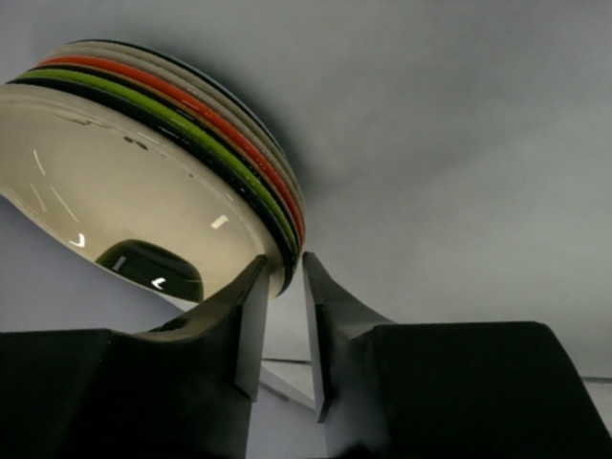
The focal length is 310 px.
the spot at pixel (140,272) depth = 20.9 centimetres
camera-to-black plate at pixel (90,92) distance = 9.6 centimetres
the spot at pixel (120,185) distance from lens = 14.9 centimetres
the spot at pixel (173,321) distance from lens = 7.6 centimetres
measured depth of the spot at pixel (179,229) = 16.7 centimetres
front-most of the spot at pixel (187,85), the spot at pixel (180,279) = the spot at pixel (187,85)
